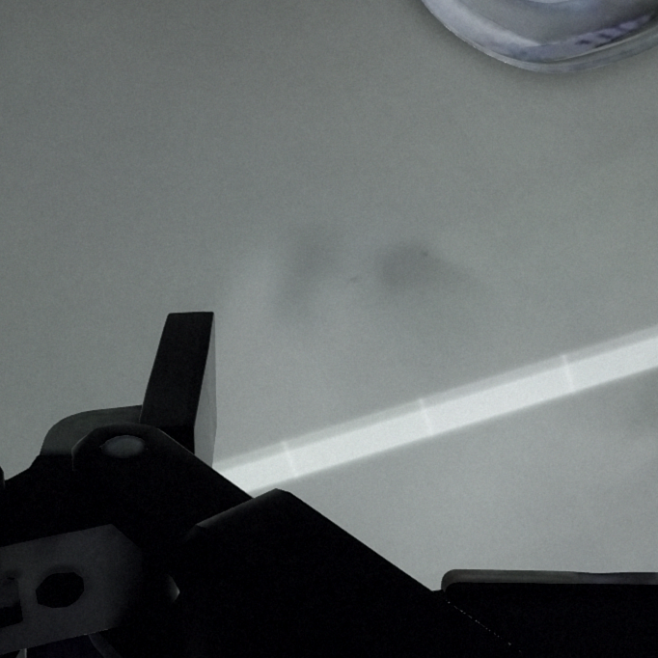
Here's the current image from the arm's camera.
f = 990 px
What's the depth to the spot at <565, 199>? 10.1 in
So how far away from us is the spot at <576, 514> in this picture? 11.5 in
How far is the spot at <93, 185> from the spot at <25, 234>? 0.9 in
Distance between the spot at <565, 199> and the spot at <576, 514> please 3.8 in
What's the distance to the spot at <516, 192> from the camera position? 10.0 in
